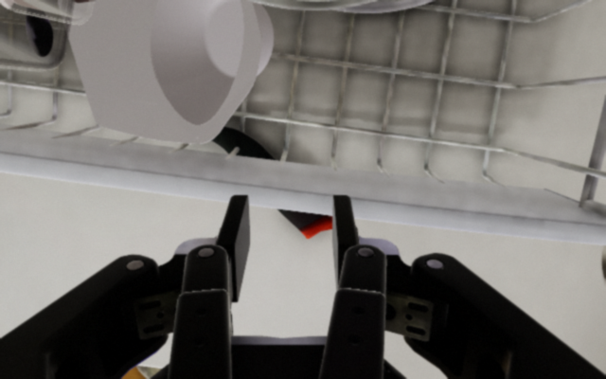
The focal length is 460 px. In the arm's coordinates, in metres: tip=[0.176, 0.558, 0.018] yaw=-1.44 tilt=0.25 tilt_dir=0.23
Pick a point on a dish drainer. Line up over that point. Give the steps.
Dish drainer: pixel (368, 189)
Spot straight below the gripper: (295, 196)
Gap right in the picture ~ 0.038 m
Gap up in the picture ~ -0.001 m
Picture right, in the arm's axes = (cos(yaw), sin(yaw)) = (cos(-1.44), sin(-1.44)) = (0.130, -0.991)
Picture up, in the arm's axes = (-sin(yaw), cos(yaw)) = (0.991, 0.130)
Move = gap right * picture right + gap up * picture up = 0.038 * (0.130, -0.991) + (-0.001) * (0.991, 0.130) = (0.004, -0.038) m
Goal = tip + move = (0.176, 0.558) + (0.004, -0.038) = (0.180, 0.520) m
Distance to move = sqrt(0.004**2 + (-0.038)**2) = 0.038 m
Lined up before moving (within 0.02 m)? 0.038 >= 0.02, so no
